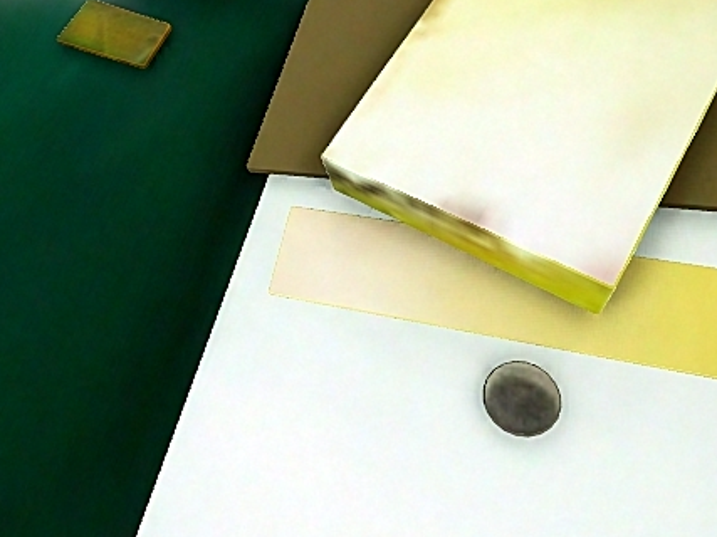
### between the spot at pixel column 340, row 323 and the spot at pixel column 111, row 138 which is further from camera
The spot at pixel column 111, row 138

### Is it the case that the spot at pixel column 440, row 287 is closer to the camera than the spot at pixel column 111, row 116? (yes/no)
Yes

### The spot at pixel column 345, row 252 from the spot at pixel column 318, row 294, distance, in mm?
Approx. 13 millimetres

